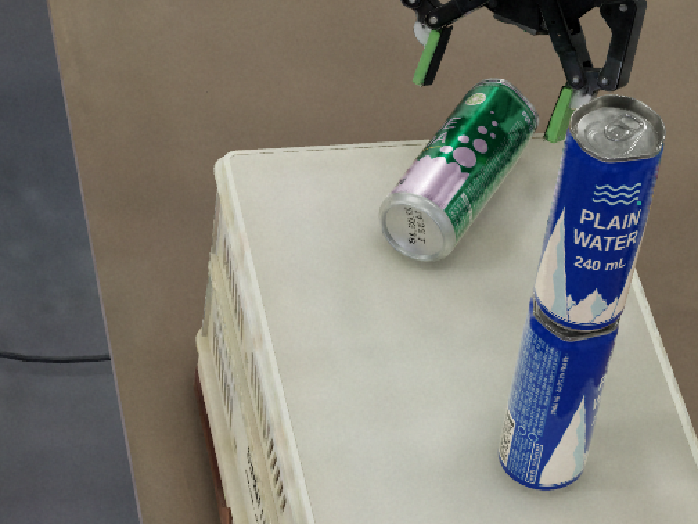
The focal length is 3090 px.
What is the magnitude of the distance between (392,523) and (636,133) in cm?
28.7

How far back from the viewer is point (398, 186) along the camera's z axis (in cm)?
191.6

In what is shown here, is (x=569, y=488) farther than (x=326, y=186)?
No

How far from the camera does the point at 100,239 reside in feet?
7.280

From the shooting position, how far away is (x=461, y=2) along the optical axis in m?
1.940

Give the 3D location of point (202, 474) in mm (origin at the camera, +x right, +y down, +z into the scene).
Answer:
(-98, 142, 2071)

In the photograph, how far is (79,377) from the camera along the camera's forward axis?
10.881 feet

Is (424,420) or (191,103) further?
(191,103)

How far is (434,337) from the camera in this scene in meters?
1.889

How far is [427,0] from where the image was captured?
1957mm

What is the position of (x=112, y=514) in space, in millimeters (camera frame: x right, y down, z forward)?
(-243, 260, 3186)

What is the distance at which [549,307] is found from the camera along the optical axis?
5.619ft

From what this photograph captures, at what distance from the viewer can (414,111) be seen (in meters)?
2.351

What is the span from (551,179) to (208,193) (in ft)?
1.159

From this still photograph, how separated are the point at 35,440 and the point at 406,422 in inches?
57.44

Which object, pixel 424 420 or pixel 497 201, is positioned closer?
pixel 424 420

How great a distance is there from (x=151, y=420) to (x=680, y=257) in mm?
427
